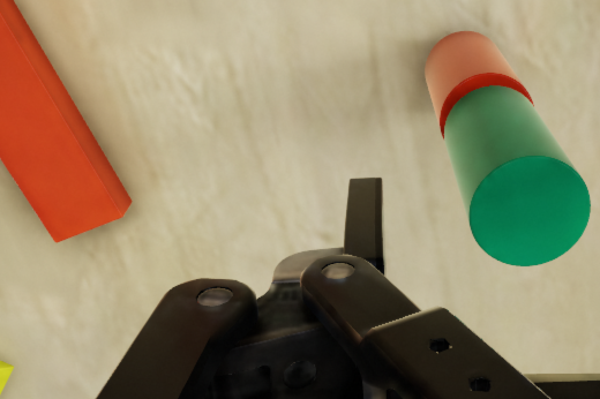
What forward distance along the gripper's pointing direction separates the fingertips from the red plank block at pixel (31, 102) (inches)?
4.5in
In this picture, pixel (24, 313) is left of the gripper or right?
Left
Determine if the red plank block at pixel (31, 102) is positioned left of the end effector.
Yes
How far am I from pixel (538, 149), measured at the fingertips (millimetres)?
20mm
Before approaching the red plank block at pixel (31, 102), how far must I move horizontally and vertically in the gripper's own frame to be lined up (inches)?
6.2in left; 0.5in down
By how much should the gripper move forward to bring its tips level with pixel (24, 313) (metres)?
0.128m
